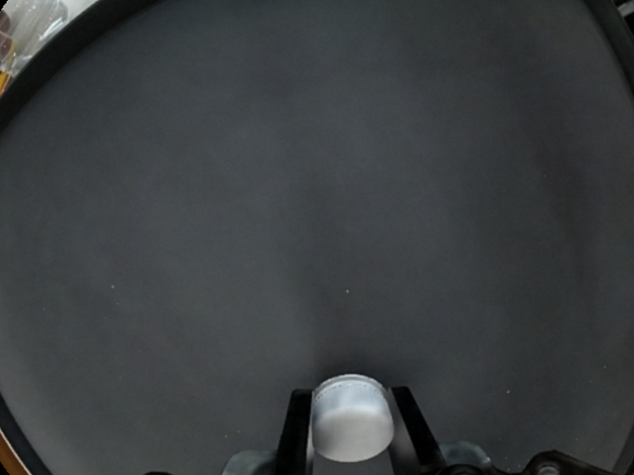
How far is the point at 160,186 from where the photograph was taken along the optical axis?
0.297ft

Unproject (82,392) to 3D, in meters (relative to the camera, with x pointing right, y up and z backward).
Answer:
(-0.131, -0.085, -0.095)

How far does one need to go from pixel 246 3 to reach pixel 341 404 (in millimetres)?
155

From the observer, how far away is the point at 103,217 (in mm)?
91

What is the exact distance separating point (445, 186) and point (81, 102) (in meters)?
0.171

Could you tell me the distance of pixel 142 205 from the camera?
91 millimetres

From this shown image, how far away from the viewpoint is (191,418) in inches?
3.71

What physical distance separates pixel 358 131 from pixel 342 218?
3.1cm

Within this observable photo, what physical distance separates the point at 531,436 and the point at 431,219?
5.84 inches

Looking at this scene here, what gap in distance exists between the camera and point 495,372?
0.092m

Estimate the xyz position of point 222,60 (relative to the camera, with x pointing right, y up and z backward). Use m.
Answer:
(-0.038, 0.069, -0.088)

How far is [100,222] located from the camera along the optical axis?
9.1cm

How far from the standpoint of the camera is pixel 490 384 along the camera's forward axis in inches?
3.64

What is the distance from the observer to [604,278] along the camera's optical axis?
90 millimetres

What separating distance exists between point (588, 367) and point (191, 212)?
0.734ft

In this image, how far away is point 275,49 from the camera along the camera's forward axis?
3.47 inches

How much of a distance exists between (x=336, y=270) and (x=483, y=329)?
65 mm

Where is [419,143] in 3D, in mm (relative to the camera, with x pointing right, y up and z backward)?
(36, 33, -89)
